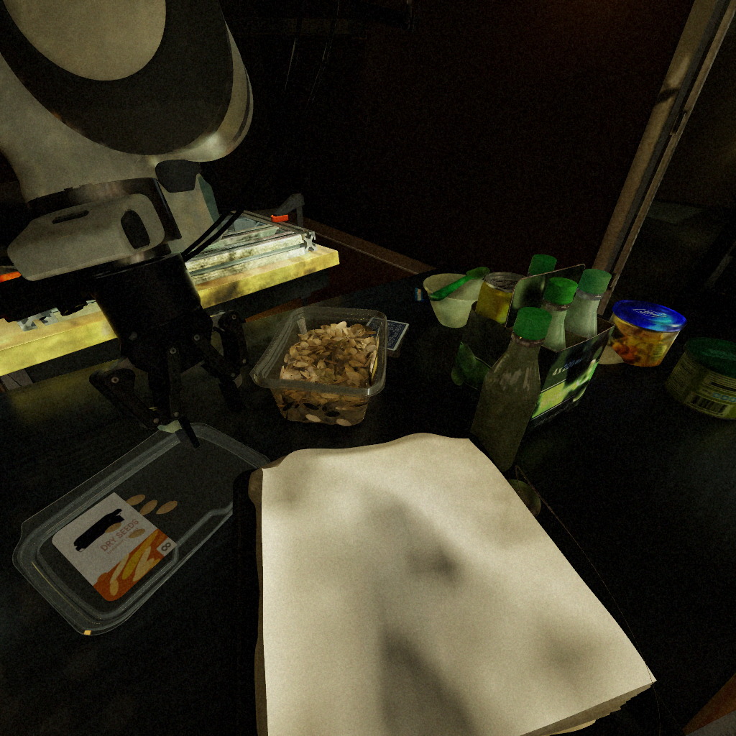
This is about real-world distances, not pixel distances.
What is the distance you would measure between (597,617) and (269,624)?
0.157 m

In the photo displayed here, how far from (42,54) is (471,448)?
0.316 meters

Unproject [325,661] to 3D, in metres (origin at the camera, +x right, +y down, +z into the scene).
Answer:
(-0.019, 0.131, 0.161)

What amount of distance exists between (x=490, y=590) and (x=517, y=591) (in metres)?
0.013

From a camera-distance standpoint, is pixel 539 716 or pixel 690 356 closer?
pixel 539 716

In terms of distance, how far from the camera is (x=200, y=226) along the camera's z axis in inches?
23.60

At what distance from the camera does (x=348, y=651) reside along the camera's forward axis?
16.4 centimetres

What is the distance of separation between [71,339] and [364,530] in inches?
19.23

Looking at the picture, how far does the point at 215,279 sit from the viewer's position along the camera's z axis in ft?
2.061

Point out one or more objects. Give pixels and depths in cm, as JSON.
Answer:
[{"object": "blue lid", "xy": [635, 310], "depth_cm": 53.1}, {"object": "bottle", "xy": [506, 412], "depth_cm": 31.5}, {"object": "clear plastic lid", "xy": [202, 479], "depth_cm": 33.6}]

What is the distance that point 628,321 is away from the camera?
0.509 meters

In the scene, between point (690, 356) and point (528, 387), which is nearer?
point (528, 387)

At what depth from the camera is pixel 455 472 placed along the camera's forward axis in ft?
0.826

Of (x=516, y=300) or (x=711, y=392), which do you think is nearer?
(x=516, y=300)

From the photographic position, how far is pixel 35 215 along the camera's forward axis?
25.0 cm

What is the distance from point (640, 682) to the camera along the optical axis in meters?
0.154

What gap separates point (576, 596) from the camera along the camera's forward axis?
7.14 inches

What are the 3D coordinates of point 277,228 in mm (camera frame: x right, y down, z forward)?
(-194, -298, 774)
